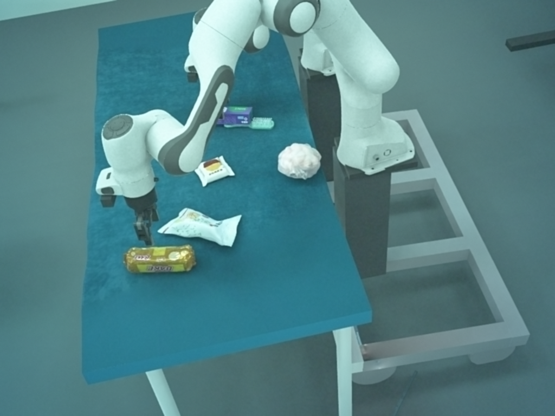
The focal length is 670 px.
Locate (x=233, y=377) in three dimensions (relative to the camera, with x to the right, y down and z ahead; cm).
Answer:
(-15.3, 58.8, 233.5)

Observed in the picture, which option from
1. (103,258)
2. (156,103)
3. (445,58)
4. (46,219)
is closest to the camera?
(103,258)

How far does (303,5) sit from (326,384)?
134.4cm

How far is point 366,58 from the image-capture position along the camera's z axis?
5.391 feet

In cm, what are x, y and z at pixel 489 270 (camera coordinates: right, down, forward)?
(72.8, 21.5, 231.5)

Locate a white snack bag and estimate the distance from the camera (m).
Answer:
[222, 235], 1.765 m

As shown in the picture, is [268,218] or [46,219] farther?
[46,219]

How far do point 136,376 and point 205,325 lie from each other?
86.6 centimetres

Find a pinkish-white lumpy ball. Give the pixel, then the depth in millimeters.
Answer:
(304, 157), 1881 millimeters

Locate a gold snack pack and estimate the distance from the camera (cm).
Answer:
[159, 262], 171.3 cm

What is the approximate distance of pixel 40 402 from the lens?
233.1 cm

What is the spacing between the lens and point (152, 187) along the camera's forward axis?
5.025 feet

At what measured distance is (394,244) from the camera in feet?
8.810

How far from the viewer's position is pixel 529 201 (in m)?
2.782

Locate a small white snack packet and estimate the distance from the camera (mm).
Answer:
[219,167], 1978 mm

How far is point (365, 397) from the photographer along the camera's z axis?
2.242 meters

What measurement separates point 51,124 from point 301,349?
1.849 metres

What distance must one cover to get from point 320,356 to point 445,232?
0.753m

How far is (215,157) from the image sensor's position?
204.6cm

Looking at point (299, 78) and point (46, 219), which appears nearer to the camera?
point (299, 78)

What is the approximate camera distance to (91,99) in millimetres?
3533
